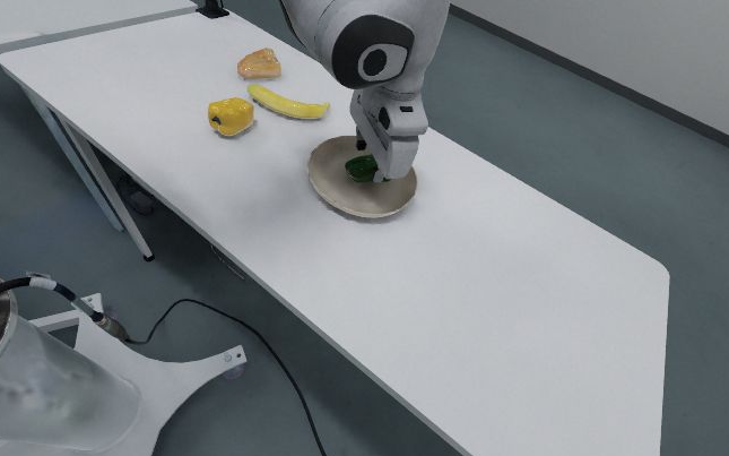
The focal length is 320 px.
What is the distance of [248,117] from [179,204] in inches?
9.55

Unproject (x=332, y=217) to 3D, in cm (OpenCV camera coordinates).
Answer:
(-6.1, -1.8, 59.7)

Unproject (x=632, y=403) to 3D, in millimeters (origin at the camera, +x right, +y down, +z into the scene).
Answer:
(414, 273, 498)

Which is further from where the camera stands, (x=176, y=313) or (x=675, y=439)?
(x=675, y=439)

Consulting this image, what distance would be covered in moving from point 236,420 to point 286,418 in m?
0.162

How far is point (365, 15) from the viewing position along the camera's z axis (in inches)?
14.65

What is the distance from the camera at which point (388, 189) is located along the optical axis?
0.669m

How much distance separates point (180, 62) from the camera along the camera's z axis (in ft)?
2.615

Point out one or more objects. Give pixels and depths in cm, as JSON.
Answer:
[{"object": "yellow pepper", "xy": [227, 119], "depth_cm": 63.2}, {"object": "yellow banana", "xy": [286, 108], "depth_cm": 73.3}, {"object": "golden brown pastry", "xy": [254, 67], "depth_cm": 80.7}]

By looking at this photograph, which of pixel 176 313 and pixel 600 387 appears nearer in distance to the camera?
pixel 600 387

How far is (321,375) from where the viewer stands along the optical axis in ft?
3.802

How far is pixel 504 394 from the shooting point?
1.514 ft

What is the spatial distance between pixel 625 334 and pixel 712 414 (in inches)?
58.86

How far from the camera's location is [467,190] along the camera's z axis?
0.731 metres

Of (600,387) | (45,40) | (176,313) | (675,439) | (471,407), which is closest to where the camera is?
(471,407)

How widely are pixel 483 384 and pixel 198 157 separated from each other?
63.5 centimetres

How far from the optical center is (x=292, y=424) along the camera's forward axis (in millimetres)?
1040

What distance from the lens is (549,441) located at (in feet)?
1.425
